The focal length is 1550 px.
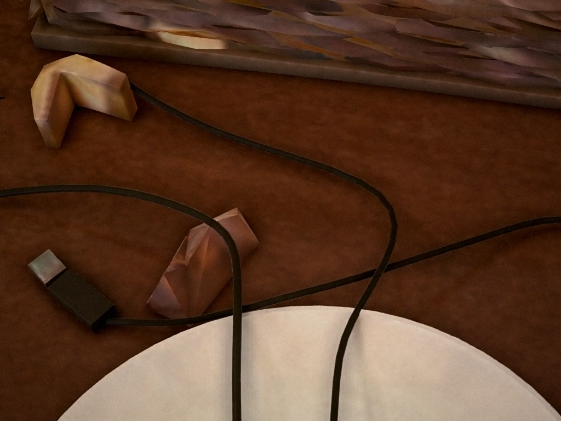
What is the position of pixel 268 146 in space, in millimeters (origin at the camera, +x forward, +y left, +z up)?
(660, 5, 27)

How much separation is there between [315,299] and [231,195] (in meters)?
0.065

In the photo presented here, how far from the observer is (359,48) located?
26.42 inches

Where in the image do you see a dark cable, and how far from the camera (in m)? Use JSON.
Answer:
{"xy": [211, 222], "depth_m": 0.608}

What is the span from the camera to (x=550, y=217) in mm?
622

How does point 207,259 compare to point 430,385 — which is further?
point 207,259

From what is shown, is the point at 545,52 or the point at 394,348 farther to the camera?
the point at 545,52

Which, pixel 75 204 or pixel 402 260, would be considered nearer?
pixel 402 260

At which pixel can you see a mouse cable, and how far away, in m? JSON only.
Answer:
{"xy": [475, 239], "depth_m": 0.614}

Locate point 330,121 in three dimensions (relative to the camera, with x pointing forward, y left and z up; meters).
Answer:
(0.673, -0.022, 0.039)

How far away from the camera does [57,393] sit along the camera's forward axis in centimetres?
60.8

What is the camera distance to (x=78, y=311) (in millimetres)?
621

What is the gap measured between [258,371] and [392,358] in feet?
0.167

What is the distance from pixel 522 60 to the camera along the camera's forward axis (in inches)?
25.50

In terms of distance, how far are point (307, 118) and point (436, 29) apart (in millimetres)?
70

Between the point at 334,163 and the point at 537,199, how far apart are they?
87 millimetres

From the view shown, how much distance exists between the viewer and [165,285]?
0.608 metres

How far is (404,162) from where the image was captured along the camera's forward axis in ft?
2.152

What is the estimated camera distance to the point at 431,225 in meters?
0.636
